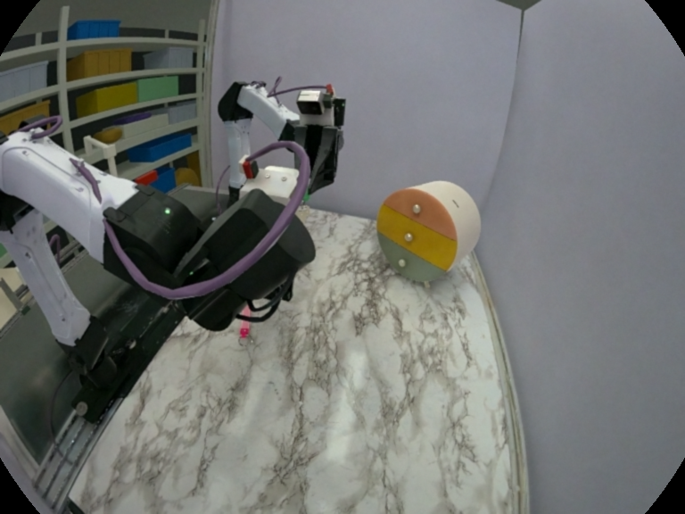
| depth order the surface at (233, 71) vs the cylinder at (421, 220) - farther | surface at (233, 71) |
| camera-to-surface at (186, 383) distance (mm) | 408 |
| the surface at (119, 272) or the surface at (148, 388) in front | surface at (119, 272) |
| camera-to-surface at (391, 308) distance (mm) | 636 |
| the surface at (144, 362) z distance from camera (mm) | 415 |
